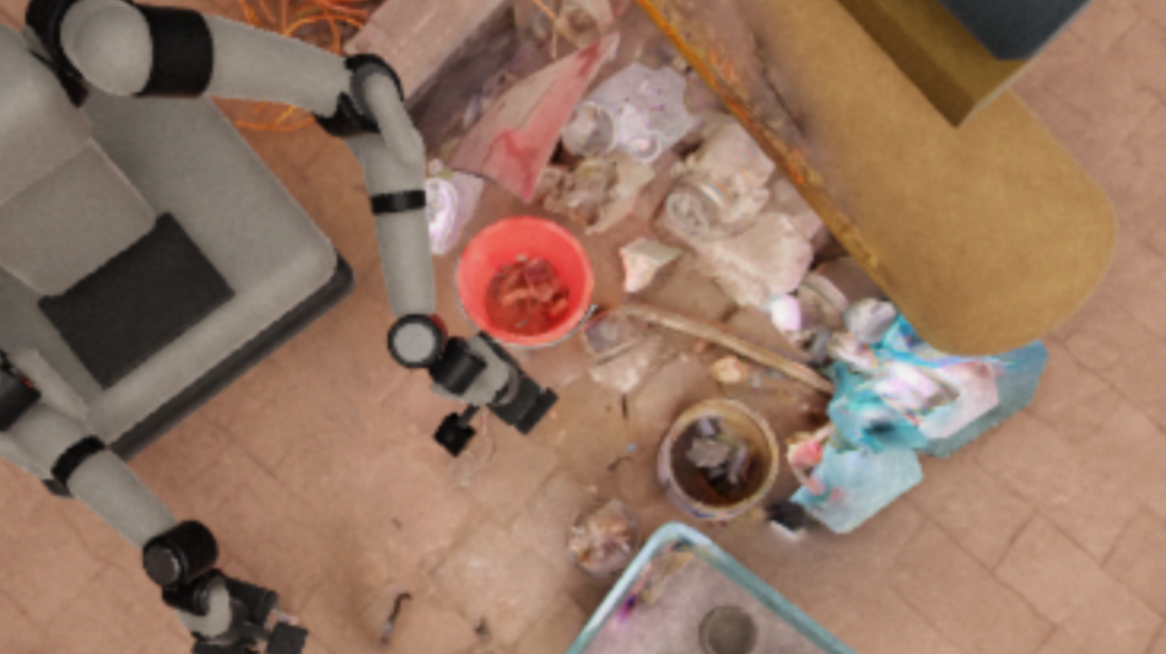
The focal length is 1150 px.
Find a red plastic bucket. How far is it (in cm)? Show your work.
Pixel: (484, 252)
Endpoints: (454, 294), (590, 271)
Apparent size = √((590 - 454)² + (294 - 271)²) = 138 px
Actual size ≈ 19.0 cm
Distance from the camera = focal length × actual size / apparent size = 1150 × 19.0 / 138 = 158.3 cm
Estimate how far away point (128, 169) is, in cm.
152.4
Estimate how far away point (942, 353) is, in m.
1.616
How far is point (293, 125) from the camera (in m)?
1.750
